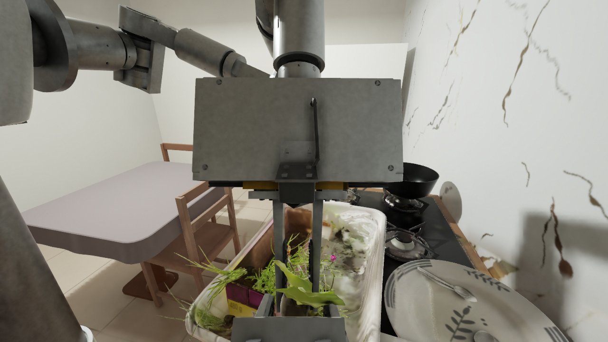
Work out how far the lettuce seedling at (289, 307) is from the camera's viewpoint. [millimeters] About 158 millimeters
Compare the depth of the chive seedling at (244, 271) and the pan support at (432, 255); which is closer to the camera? The chive seedling
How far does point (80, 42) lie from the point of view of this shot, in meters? About 0.427 meters
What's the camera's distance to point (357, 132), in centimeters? About 17.9 centimeters
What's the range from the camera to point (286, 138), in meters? About 0.179 meters
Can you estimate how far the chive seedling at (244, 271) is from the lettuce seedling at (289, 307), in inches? About 10.7 inches
